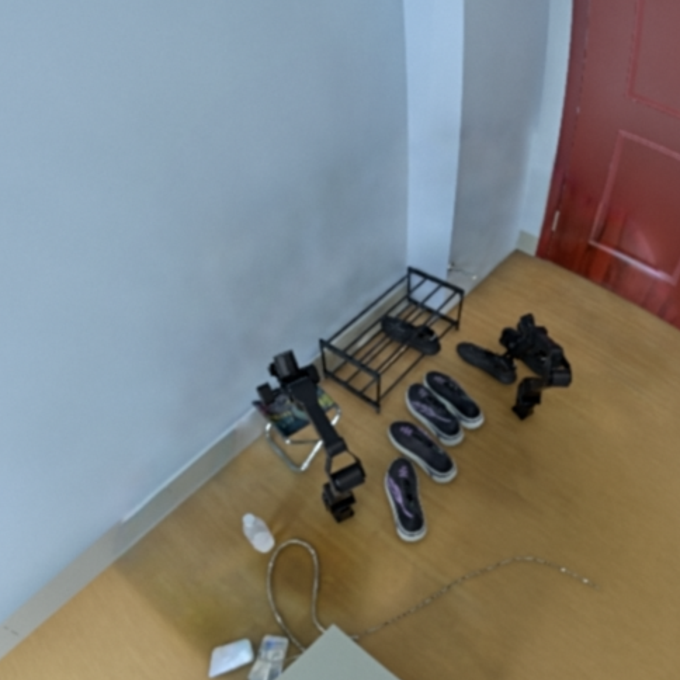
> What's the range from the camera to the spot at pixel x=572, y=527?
around 1.18 m
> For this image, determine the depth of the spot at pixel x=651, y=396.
around 1.51 m
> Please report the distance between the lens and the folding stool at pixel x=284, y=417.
around 1.31 m
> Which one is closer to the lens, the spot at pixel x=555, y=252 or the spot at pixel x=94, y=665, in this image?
the spot at pixel x=94, y=665
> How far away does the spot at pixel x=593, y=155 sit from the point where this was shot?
around 1.67 m
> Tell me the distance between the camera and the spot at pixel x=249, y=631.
around 1.02 m
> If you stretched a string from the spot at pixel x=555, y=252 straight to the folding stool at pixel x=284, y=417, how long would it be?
around 1.74 m
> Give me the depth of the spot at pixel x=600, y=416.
around 1.47 m
